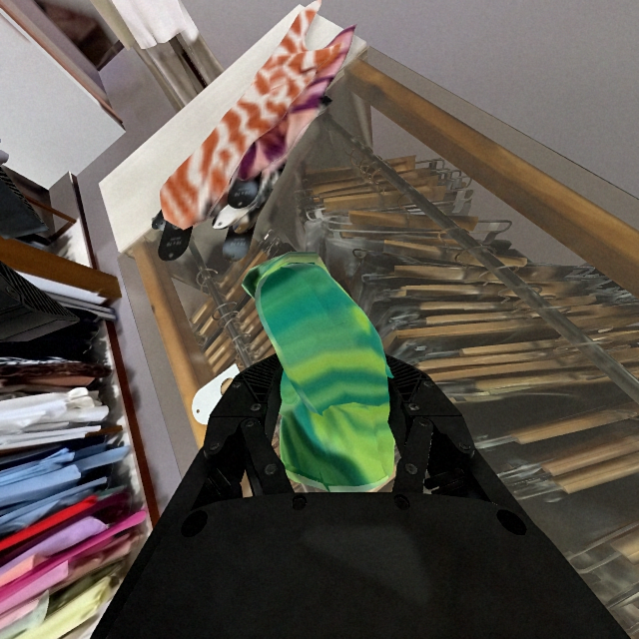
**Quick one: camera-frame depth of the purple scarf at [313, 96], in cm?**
That's 37.3 cm.

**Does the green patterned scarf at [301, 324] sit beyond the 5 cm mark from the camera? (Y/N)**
Y

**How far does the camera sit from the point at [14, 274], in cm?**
Roughly 11.0 cm from the viewpoint.

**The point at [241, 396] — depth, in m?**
Around 0.115 m.

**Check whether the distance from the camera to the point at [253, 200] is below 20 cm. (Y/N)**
N

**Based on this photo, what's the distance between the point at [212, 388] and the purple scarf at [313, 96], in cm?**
Close to 49.0 cm.

